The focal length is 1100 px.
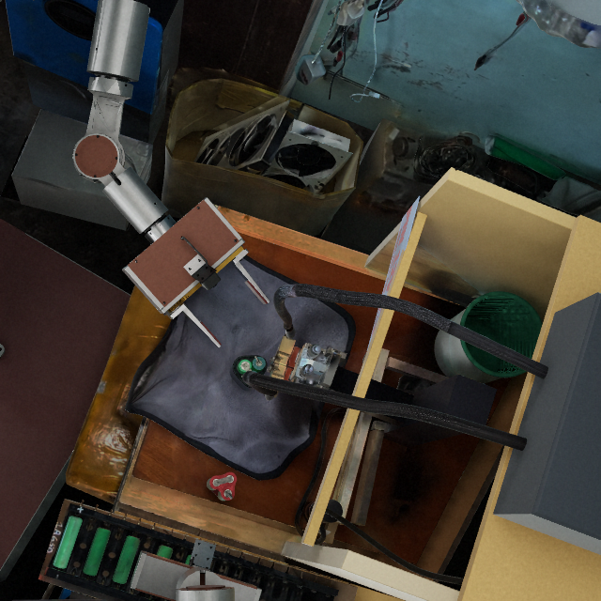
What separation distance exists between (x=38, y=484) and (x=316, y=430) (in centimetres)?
63.1

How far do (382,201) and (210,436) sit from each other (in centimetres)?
95.3

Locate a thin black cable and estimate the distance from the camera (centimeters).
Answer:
(380,547), 133.5 centimeters

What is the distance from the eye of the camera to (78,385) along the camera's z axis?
201.6cm

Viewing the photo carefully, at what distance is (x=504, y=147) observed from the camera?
2321 millimetres

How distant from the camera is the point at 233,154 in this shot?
2.186 metres

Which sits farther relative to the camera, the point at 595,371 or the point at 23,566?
the point at 23,566

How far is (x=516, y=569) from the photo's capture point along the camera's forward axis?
3.827 ft

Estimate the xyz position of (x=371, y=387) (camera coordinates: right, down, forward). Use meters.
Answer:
(0.094, 0.115, 1.464)

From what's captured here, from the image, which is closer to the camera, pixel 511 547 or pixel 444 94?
pixel 511 547

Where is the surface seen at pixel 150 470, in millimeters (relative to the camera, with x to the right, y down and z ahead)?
(-211, 240, 1558)

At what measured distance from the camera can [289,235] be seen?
1685 millimetres

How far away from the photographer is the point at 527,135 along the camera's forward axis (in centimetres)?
227.8

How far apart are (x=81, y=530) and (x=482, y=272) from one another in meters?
0.654

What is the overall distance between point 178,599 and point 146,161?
1.021 m

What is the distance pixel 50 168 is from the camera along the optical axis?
196.8 cm

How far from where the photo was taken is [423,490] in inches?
63.50

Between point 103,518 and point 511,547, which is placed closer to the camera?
point 511,547
